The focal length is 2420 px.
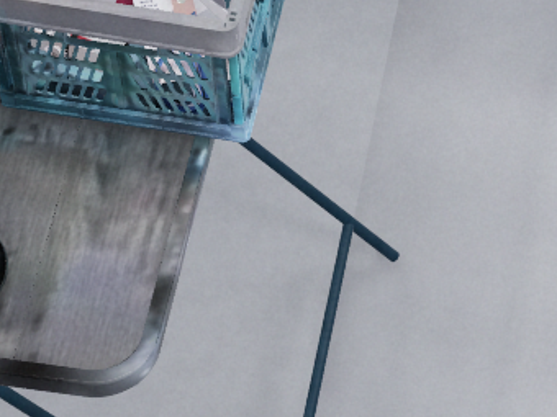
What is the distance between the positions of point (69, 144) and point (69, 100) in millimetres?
35

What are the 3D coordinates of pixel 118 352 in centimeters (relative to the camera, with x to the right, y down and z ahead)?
(-11.6, 10.5, 175.4)

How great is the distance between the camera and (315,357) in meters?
2.50

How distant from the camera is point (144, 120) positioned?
6.076ft

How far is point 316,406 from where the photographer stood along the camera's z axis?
2.47 metres

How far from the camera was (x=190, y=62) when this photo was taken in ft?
5.84

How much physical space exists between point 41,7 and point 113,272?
8.00 inches

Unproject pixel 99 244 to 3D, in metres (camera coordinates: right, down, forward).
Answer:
(-0.134, 0.027, 1.804)

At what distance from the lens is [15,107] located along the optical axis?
1.87m

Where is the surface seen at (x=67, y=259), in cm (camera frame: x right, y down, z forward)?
(-15.7, 3.8, 179.8)

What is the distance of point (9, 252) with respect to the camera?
70.99 inches

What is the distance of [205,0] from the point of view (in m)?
1.90

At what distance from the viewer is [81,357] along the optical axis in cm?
175.3

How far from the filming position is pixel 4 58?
6.011 feet
